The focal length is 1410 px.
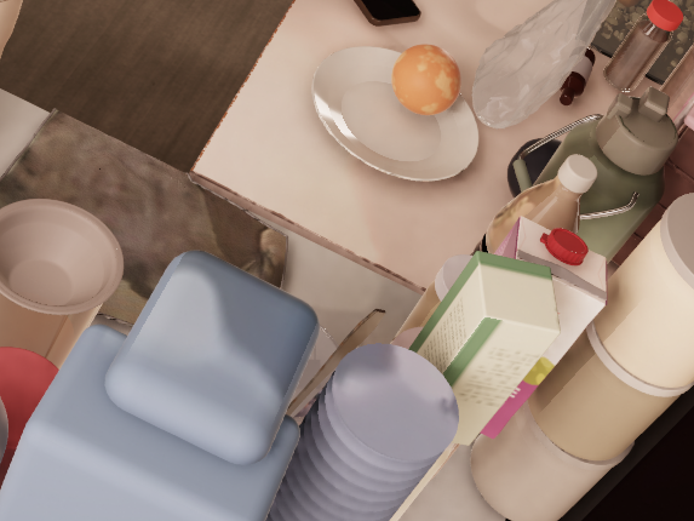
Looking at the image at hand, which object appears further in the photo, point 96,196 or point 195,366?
point 96,196

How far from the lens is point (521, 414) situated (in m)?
1.199

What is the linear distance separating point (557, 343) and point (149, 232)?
424mm

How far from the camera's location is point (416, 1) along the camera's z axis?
1.673 m

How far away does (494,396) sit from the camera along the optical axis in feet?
3.290

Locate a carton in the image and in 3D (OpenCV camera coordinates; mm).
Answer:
(497, 303), at (100, 29, 941)

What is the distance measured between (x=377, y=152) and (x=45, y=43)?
128.3cm

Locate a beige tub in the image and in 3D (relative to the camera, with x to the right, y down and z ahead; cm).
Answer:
[550,487], at (17.4, 19.4, 120.5)

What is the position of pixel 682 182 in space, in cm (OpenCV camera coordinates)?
(33.8, -7.8, 140.6)

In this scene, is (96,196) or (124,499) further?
(96,196)

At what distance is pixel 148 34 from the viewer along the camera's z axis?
2.700 metres

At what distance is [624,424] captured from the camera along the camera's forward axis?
44.53 inches

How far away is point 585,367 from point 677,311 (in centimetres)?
11.0

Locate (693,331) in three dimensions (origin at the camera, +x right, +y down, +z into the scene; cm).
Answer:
(25.7, 5.3, 103.7)

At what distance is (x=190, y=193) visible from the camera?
1.344 metres

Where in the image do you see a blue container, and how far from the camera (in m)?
(167,440), 0.818 m

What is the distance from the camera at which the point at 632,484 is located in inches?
47.13

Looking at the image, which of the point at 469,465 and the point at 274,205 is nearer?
the point at 469,465

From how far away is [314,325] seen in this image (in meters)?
0.889

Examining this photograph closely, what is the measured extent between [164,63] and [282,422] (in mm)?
1897
